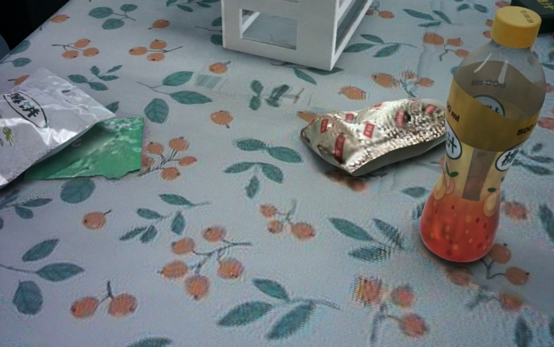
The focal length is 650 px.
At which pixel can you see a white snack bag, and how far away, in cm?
(37,109), 64.1 cm

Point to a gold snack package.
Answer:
[352,145]

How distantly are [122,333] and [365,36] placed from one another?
0.526 meters

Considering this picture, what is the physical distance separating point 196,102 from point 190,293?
0.890ft

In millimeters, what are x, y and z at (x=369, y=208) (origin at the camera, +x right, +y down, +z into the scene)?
(87, 33, 609)

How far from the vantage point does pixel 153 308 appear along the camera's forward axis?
518 millimetres

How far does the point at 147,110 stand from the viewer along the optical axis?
720 mm

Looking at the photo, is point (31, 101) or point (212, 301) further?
point (31, 101)

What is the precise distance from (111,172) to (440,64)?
1.402ft

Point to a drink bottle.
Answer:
(511, 97)

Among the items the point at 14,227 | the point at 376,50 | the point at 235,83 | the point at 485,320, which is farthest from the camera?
the point at 376,50

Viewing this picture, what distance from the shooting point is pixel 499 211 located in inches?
21.23

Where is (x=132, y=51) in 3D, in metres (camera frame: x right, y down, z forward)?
(-0.182, -0.154, 0.816)

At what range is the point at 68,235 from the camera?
1.887ft

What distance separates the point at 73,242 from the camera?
1.867 feet

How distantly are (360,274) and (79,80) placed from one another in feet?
1.377

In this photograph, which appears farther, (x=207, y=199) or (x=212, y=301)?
(x=207, y=199)

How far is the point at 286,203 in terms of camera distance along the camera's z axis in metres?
0.613

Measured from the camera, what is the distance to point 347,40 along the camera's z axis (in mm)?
838

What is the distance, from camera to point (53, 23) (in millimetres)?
867
